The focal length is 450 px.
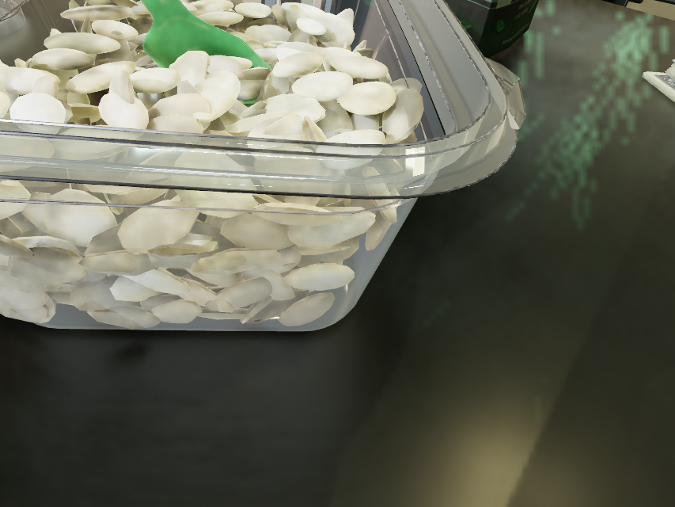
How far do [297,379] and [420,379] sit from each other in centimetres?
3.2

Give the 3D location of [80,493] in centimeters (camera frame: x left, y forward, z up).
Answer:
(5.1, 9.0, -4.8)

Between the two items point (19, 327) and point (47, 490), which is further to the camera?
point (19, 327)

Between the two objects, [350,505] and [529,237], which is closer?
[350,505]

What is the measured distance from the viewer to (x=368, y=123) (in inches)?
4.46

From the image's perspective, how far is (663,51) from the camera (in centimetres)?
33.5

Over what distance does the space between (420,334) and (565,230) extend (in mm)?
80

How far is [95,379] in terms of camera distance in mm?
108

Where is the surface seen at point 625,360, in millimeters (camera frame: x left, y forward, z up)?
(-81, 124, -30)

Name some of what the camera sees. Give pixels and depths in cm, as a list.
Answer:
- seed (338, 81): 11.4 cm

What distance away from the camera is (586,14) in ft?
1.289

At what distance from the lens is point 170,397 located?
0.348ft

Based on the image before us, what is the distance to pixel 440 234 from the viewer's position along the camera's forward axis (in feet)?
0.515

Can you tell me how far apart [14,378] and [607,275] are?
0.174 meters

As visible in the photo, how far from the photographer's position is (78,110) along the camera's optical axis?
0.342ft

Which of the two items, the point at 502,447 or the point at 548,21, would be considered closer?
the point at 502,447

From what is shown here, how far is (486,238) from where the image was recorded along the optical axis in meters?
0.158
